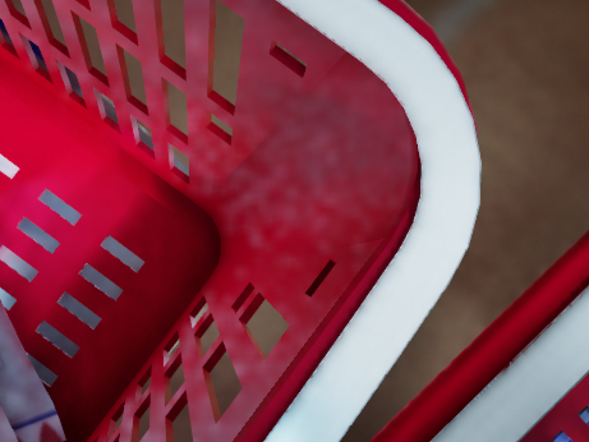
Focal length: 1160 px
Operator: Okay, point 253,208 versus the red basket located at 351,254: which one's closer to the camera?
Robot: The red basket located at 351,254.
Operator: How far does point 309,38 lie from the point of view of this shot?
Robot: 7.2 inches.
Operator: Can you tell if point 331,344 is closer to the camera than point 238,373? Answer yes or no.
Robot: Yes.
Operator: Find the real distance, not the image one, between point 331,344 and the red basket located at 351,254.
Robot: 0.8 inches.
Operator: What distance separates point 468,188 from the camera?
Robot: 6.5 inches.
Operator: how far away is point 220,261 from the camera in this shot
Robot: 14.6 inches.
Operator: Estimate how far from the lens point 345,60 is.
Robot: 7.1 inches.
